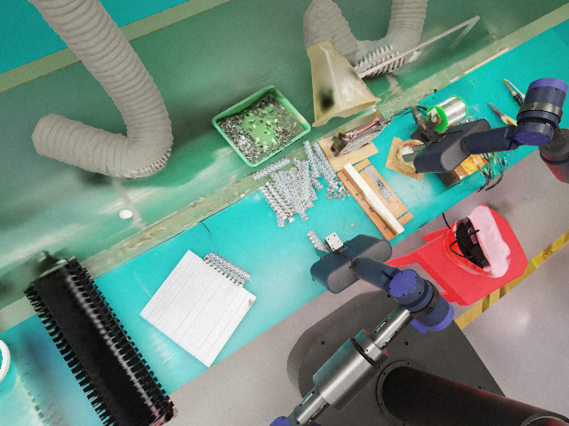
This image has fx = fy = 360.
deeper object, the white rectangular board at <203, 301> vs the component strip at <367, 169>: The component strip.
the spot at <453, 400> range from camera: 812 millimetres.
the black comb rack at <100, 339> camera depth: 757 millimetres.
